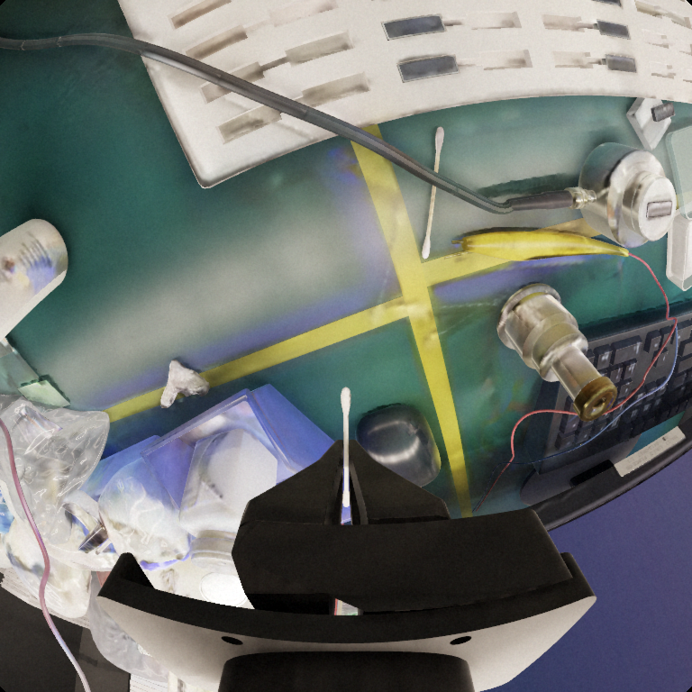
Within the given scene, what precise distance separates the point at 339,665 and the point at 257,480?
0.645ft

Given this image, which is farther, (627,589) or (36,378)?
(36,378)

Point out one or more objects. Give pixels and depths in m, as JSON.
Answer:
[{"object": "black cable", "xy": [319, 121], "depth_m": 0.104}, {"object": "cotton swab", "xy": [344, 399], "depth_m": 0.130}]

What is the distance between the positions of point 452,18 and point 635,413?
334 mm

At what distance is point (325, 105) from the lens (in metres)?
0.11

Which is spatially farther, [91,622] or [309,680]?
[91,622]

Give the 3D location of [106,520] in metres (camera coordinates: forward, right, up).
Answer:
(0.190, -0.188, -0.137)

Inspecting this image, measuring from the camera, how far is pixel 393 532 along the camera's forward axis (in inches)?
2.46

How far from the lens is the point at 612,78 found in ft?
0.29

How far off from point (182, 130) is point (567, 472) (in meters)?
0.47

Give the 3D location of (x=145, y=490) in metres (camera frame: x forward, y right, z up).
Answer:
(0.189, -0.140, -0.101)

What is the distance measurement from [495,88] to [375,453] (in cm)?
22.8

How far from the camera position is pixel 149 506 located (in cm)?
19.1

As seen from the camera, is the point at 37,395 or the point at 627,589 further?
the point at 37,395

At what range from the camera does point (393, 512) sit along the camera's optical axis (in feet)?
0.22

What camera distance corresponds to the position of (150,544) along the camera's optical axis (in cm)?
19.3

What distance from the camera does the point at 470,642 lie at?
0.134 feet

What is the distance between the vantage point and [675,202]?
4.23 inches
